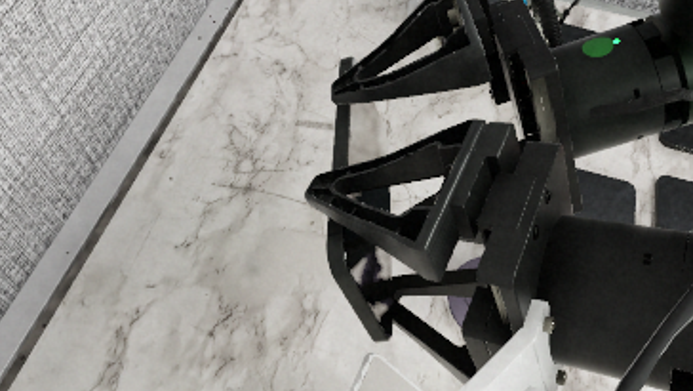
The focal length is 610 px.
What depth does the camera see pixel (553, 340) at?
A: 0.113 m B: 0.211 m C: 0.394 m
B
How far into the scene is the black phone at (353, 269), counting from the camera?
A: 0.120 m B: 0.059 m C: 0.246 m
C
Estimate the distance between the camera and pixel (377, 340).
A: 0.277 m B: 0.142 m C: 0.038 m D: 0.073 m
A
Figure out whether pixel (642, 294) or pixel (311, 151) is nearer the camera.
A: pixel (311, 151) B: pixel (642, 294)
B
